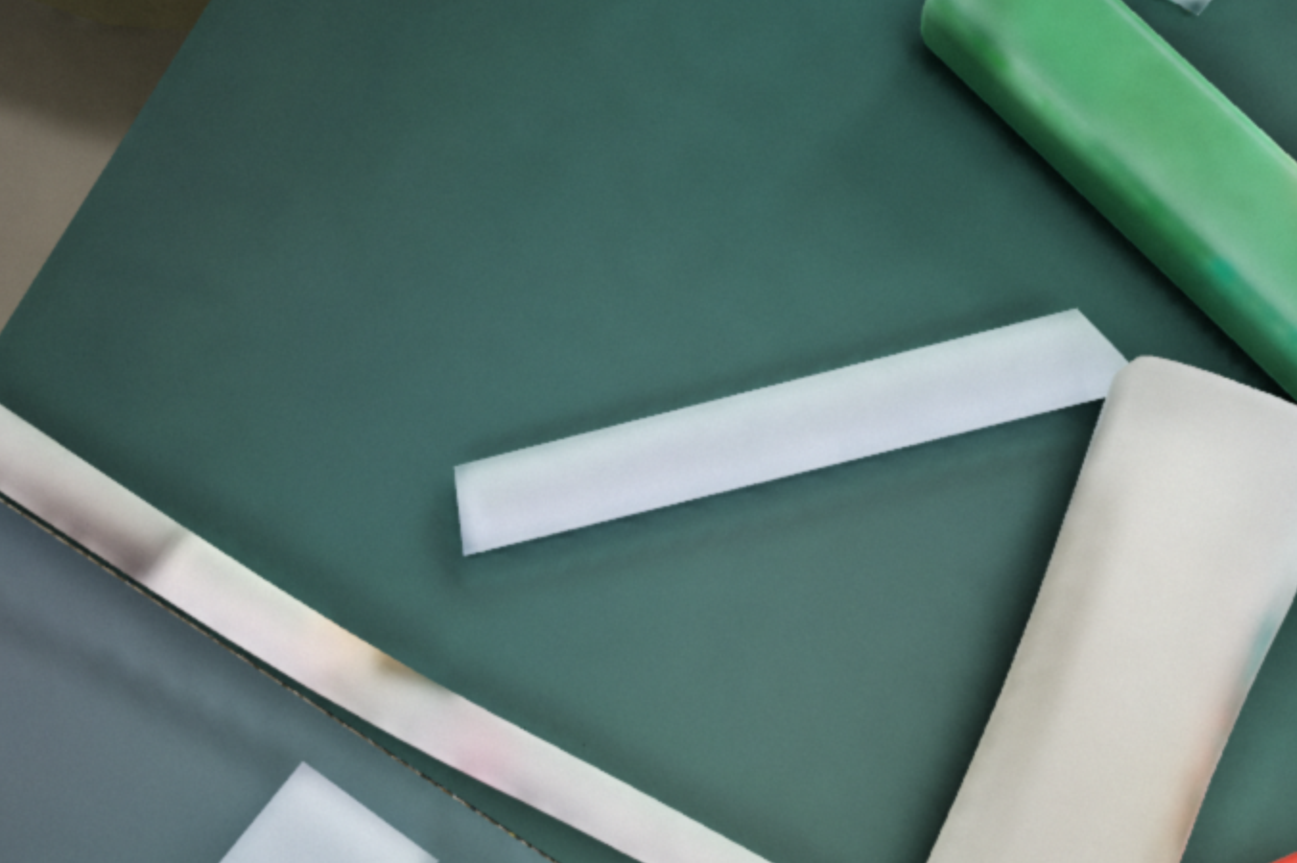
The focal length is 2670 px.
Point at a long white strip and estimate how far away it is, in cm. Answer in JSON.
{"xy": [488, 503], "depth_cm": 37.9}
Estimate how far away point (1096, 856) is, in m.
0.341
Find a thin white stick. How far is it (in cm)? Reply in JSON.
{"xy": [288, 622], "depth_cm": 37.5}
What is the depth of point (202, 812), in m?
0.371
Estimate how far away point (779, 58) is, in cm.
39.9
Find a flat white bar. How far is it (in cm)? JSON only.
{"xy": [1257, 474], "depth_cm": 35.4}
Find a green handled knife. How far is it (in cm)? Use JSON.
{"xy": [1269, 246], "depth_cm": 36.9}
